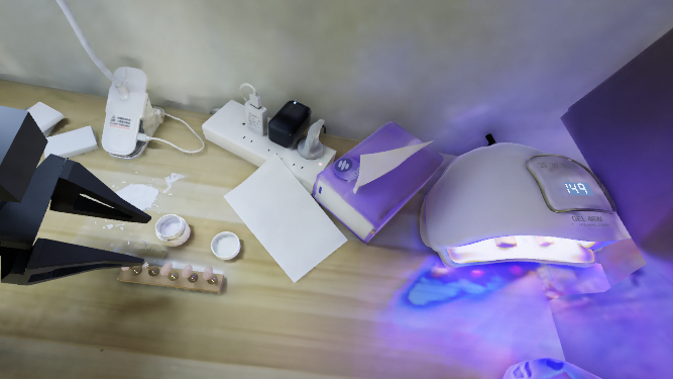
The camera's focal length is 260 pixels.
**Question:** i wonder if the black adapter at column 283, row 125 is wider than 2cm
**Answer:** yes

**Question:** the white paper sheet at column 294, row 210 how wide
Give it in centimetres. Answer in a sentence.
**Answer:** Measured across, the white paper sheet at column 294, row 210 comes to 9.2cm.

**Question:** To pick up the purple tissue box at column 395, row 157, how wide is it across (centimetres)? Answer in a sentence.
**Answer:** In reality, the purple tissue box at column 395, row 157 is 9.8cm wide.

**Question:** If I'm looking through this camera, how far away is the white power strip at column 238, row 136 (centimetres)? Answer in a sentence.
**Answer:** The white power strip at column 238, row 136 appears at a camera distance of 36.7cm.

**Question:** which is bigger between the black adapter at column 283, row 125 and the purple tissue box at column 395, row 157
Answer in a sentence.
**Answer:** Setting the black adapter at column 283, row 125 against the purple tissue box at column 395, row 157, the bigger one is the purple tissue box.

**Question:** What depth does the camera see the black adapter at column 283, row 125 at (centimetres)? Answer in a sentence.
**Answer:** Looking through the camera, the black adapter at column 283, row 125 is about 34.3cm away.

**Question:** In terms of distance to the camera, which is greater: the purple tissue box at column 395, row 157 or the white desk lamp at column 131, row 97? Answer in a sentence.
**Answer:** Between the white desk lamp at column 131, row 97 and the purple tissue box at column 395, row 157, the one that lies farther from the camera is the white desk lamp.

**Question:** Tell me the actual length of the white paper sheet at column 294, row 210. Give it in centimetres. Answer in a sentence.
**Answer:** Measured end to end, the white paper sheet at column 294, row 210 is approximately 15.0cm.

